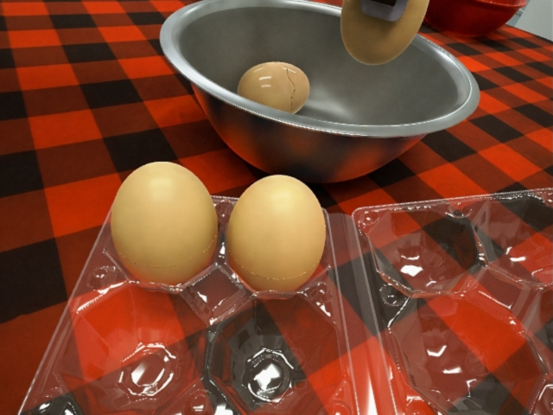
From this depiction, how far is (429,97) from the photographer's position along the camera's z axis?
0.241m

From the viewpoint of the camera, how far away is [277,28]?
286mm

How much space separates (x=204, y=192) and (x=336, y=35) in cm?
22.2

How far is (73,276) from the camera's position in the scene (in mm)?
165

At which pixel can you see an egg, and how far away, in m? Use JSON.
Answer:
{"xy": [149, 234], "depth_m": 0.126}

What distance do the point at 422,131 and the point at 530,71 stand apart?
44.7 centimetres

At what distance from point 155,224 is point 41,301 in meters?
0.078

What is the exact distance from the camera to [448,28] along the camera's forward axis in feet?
1.723

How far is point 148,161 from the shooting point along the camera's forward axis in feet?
0.754

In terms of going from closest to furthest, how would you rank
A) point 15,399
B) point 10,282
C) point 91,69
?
point 15,399 < point 10,282 < point 91,69

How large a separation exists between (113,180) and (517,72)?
519 millimetres

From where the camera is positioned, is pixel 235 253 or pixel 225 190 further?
pixel 225 190

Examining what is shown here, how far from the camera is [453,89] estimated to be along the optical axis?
0.715 feet

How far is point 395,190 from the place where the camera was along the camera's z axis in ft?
0.808

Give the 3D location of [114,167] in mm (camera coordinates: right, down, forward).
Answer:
(-105, -26, 221)

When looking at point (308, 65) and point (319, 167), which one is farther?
point (308, 65)

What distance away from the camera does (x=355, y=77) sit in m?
0.295

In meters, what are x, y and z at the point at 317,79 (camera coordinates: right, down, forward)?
(0.037, -0.114, 0.306)
